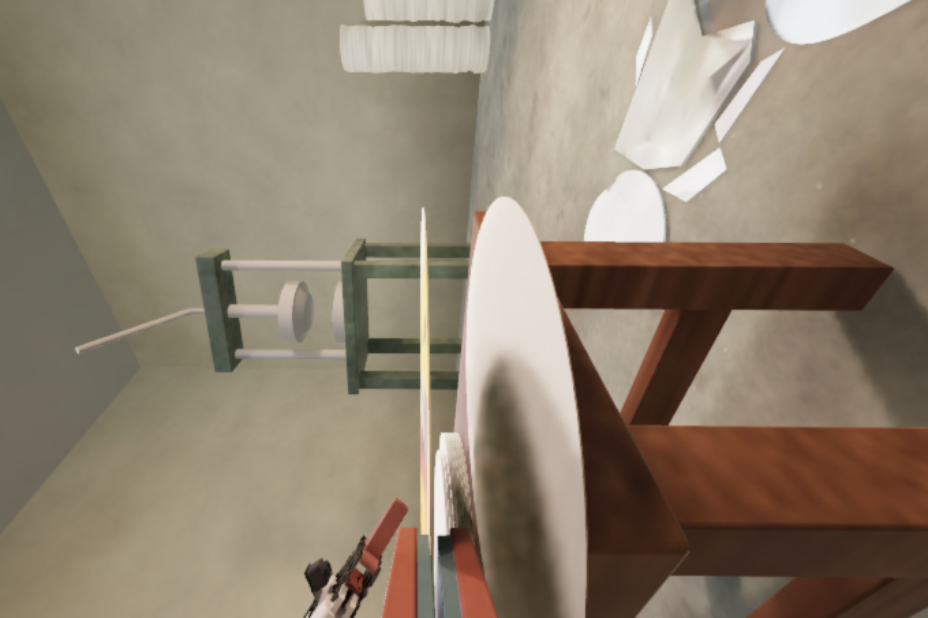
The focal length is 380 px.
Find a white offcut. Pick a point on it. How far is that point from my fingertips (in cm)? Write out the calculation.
Where the fingertips would meet: pixel (434, 582), depth ~ 8.3 cm
White offcut: pixel (689, 184), depth ~ 47.8 cm
Forward = object depth - fingertip depth = 47.8 - 8.3 = 39.5 cm
Right of the fingertips ~ 34.2 cm
Down from the fingertips ~ -17.3 cm
Total distance = sqrt(forward**2 + right**2 + down**2) = sqrt(39.5**2 + 34.2**2 + (-17.3)**2) = 55.0 cm
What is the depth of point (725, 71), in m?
0.42
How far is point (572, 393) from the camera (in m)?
0.09
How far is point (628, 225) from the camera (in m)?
0.61
